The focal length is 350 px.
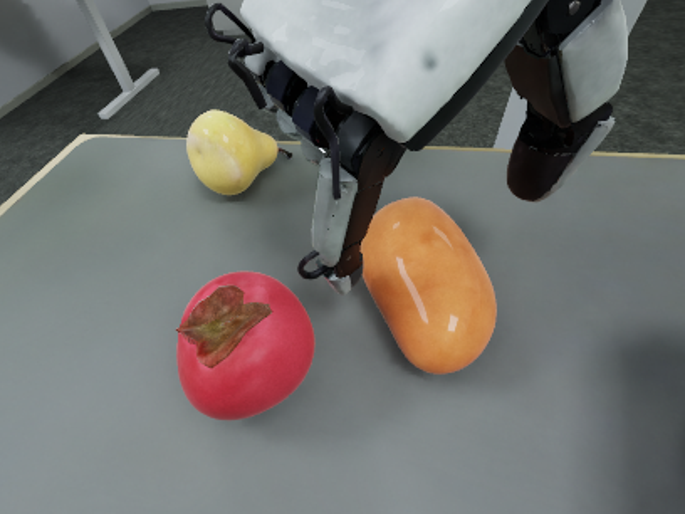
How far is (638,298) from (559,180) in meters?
0.102

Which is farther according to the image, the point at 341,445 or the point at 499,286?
the point at 499,286

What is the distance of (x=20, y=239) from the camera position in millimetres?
312

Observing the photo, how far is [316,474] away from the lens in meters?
0.177

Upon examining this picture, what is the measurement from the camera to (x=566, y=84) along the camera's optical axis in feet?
0.534

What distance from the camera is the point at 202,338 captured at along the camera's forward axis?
0.533 ft

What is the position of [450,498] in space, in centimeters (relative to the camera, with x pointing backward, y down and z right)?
(-17.3, 11.9, 5.0)

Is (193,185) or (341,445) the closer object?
(341,445)

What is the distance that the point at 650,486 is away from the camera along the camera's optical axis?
180mm

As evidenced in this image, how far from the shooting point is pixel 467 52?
113 millimetres

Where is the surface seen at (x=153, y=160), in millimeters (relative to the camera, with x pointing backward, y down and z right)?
(-390, -110, -225)

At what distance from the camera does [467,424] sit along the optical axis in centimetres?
19.6

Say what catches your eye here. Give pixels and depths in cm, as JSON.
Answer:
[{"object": "orange oval fruit", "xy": [418, 259], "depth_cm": 20.6}, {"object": "yellow pear", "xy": [225, 148], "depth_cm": 28.9}]

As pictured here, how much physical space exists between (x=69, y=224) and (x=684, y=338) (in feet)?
1.589

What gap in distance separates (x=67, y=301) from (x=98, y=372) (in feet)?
0.278

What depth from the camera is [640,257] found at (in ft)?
0.884

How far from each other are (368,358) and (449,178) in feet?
0.610

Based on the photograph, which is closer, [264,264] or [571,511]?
[571,511]
